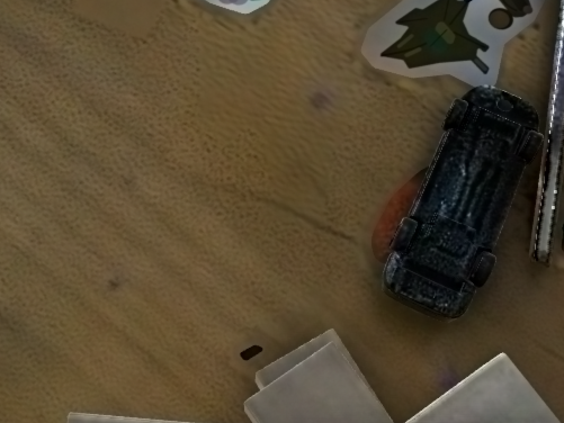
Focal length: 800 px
Q: What width must the gripper clear to close on the black toy car (centimeters)?
A: ~2.5 centimetres
Q: The black toy car is how far from the camera (centimeters)?
A: ~21.8 centimetres
